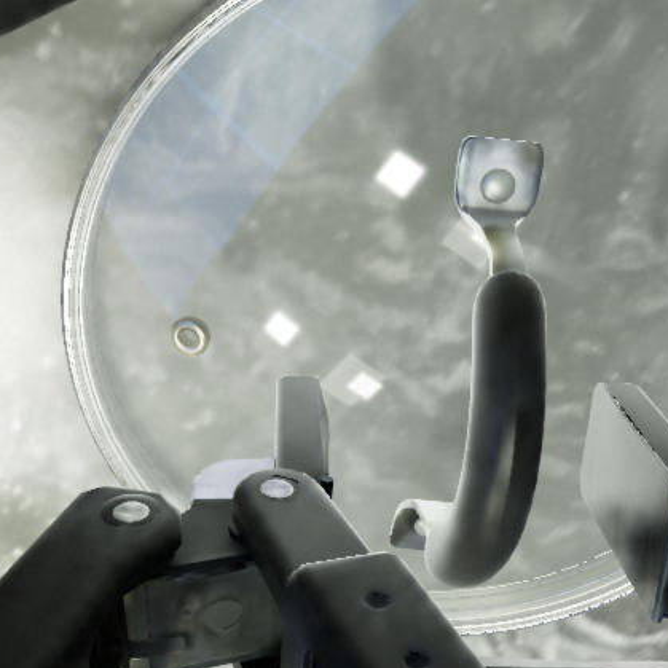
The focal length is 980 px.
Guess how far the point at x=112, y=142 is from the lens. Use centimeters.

The point at x=112, y=142 sits 19.1 centimeters from the camera.

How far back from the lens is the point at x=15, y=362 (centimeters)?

In this image, the depth of the point at x=15, y=362 is roughly 22.7 centimeters.

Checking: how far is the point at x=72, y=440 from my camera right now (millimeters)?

The point at x=72, y=440 has a depth from the camera of 237 millimeters.

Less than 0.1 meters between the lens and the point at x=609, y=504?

no

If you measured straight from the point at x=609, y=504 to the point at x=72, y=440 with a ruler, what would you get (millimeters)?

A straight line from the point at x=609, y=504 to the point at x=72, y=440 would be 132 millimeters long.

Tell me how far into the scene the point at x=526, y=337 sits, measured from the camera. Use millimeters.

The estimated depth of the point at x=526, y=337 from the camera is 157 millimeters.

